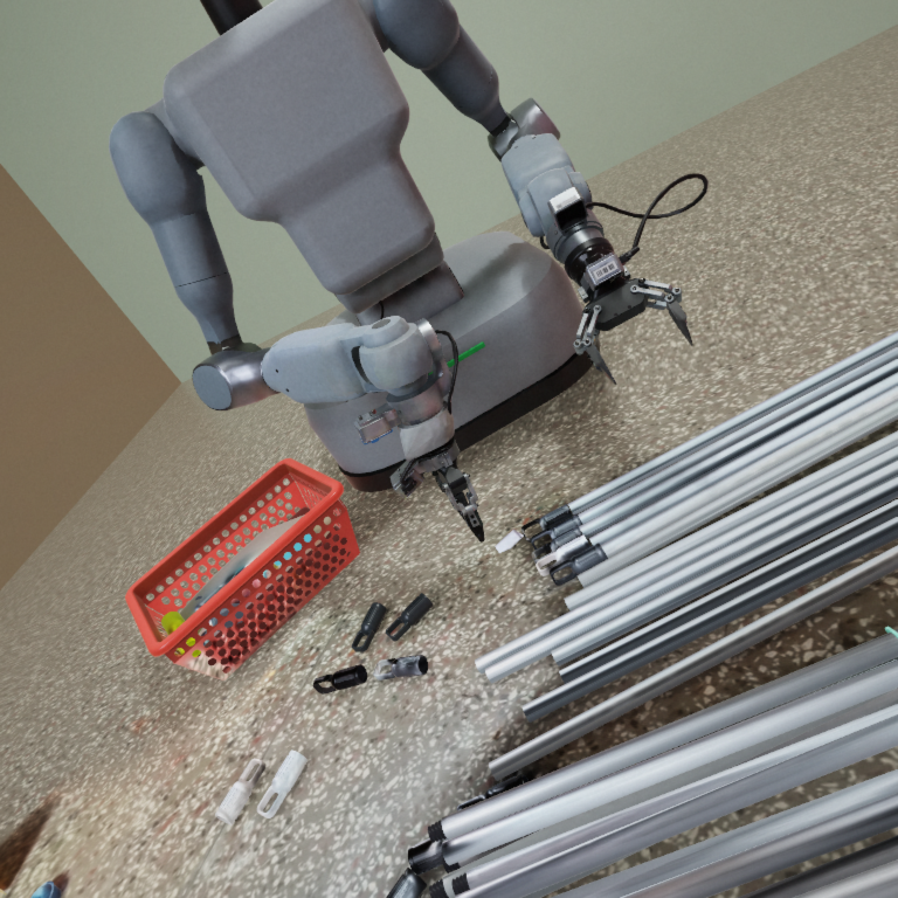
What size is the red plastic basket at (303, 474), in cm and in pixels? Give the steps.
Actual size ≈ 40.3 cm
Opposite edges: (153, 655), (340, 482)
Size in the image = sqrt((340 - 153)^2 + (655 - 482)^2) = 255 px
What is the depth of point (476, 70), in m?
1.077
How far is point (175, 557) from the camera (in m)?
1.335
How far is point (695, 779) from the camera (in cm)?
62.9
